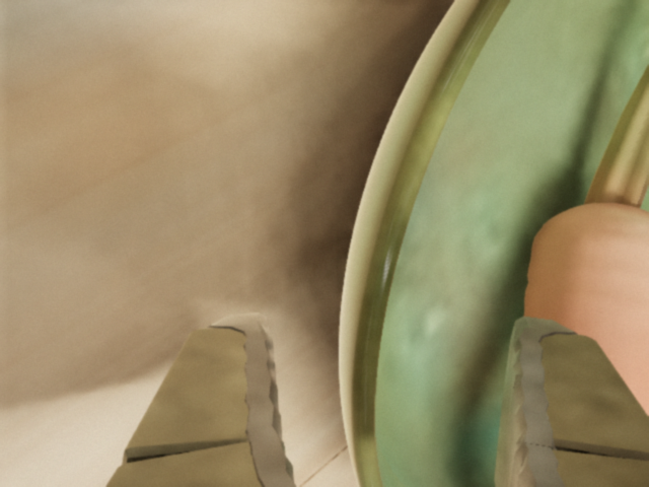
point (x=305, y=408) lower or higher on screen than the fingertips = lower
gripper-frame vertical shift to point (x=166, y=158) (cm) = 3.9 up
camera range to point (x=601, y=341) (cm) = 18.0
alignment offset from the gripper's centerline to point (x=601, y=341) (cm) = 5.8 right; 1.7 down
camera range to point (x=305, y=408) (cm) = 18.5
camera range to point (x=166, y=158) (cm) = 13.4
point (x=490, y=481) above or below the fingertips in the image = below
